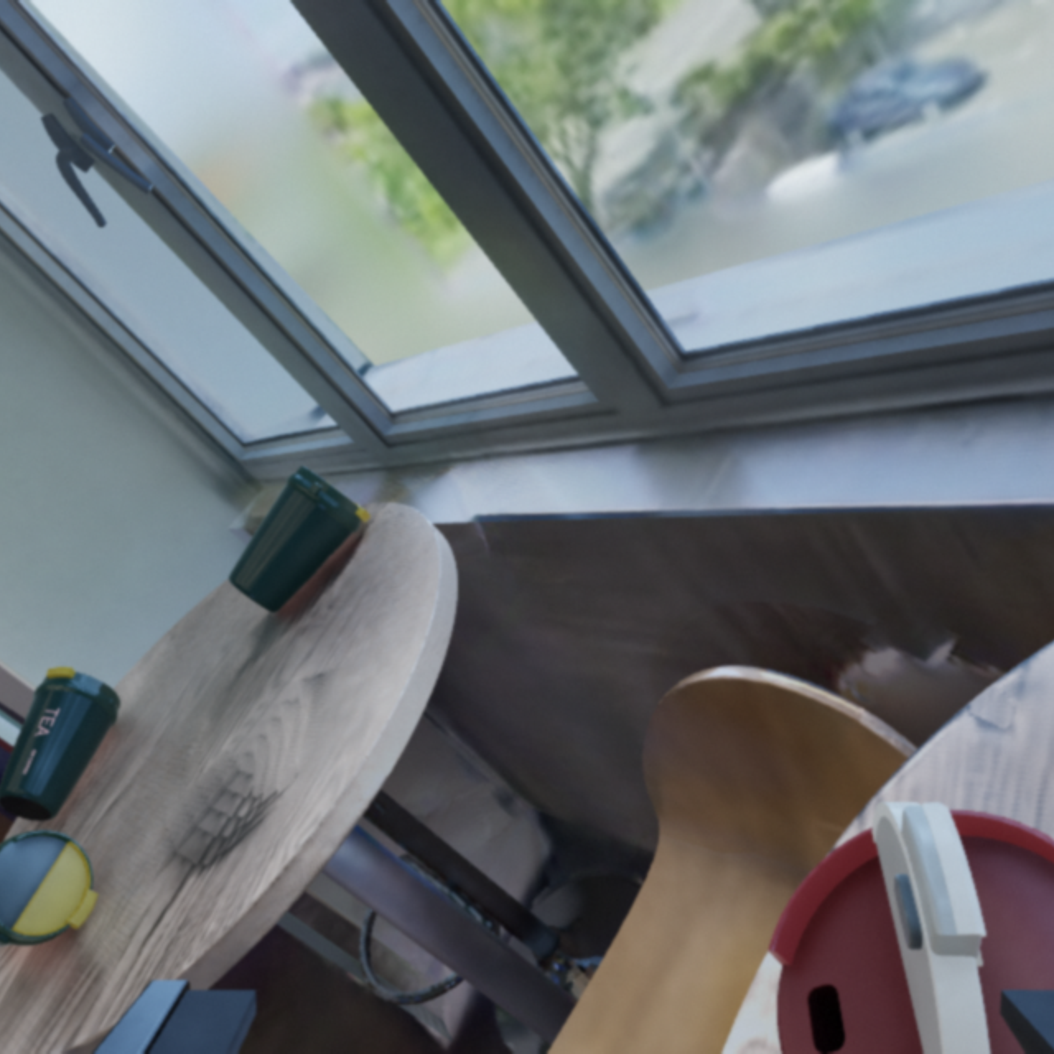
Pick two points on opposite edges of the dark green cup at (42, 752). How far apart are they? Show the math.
Physical size ≈ 7.4 cm
Edges: (16, 739), (83, 773)
Apparent size = √((83 - 16)² + (773 - 739)²) = 75 px
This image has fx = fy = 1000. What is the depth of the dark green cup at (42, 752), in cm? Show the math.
Depth = focal length × physical size / apparent size = 1000 × 7.4 / 75 = 98.7 cm
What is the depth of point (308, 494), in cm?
99.0
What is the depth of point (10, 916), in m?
0.781
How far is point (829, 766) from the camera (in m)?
0.690
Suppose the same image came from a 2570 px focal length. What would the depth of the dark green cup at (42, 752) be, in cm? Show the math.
Depth = focal length × physical size / apparent size = 2570 × 7.4 / 75 = 253.6 cm
